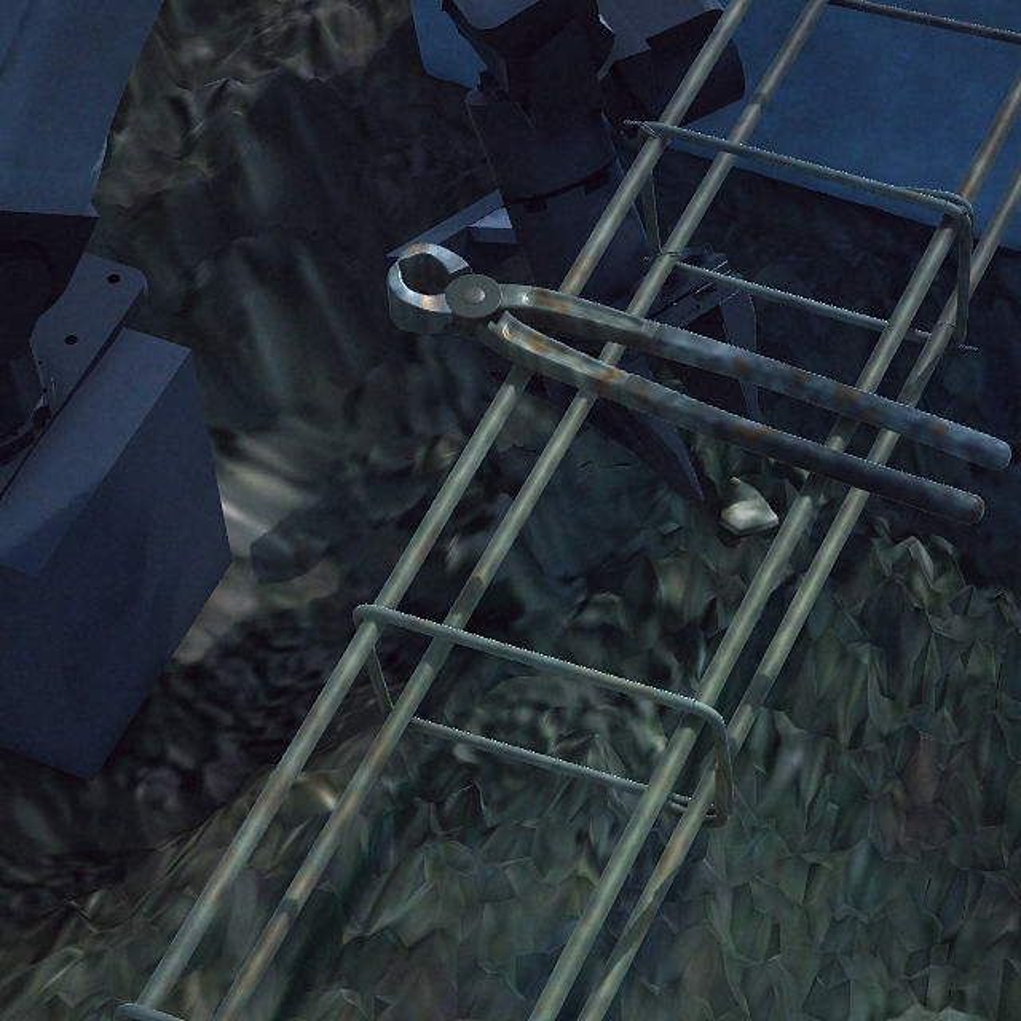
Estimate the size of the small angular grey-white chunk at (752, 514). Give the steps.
Real size ≈ 2.8 cm
Opposite edges: (722, 499), (775, 525)
Apparent size = √((775 − 722)² + (525 − 499)²) = 59 px
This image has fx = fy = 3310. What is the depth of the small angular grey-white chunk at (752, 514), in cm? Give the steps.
Depth = focal length × real size ÷ apparent size = 3310 × 2.8 ÷ 59 = 157.1 cm
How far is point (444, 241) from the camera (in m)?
1.582
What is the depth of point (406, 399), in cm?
164.3
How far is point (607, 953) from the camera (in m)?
1.401
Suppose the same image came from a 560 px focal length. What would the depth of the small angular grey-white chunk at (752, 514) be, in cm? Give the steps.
Depth = focal length × real size ÷ apparent size = 560 × 2.8 ÷ 59 = 26.6 cm
